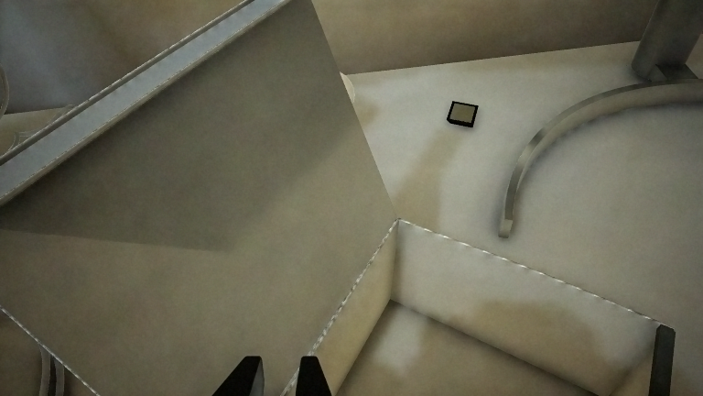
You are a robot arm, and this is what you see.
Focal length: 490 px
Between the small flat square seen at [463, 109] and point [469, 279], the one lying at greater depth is the small flat square seen at [463, 109].
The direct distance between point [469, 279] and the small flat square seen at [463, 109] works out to 225 mm.
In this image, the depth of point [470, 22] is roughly 504 mm.
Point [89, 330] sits 134 mm from the camera.
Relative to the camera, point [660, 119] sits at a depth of 437 mm.
